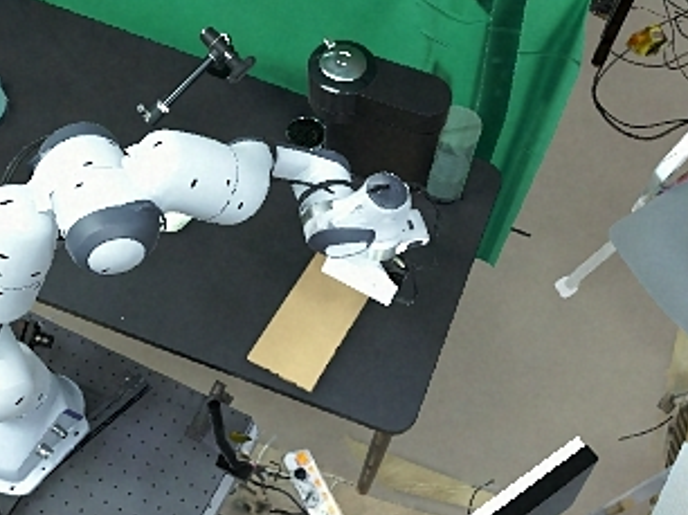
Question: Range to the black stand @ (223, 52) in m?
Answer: 1.67 m, roughly.

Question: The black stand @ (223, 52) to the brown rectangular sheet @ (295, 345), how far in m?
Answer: Roughly 0.62 m.

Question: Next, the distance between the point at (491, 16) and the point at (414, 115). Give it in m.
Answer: ~0.28 m

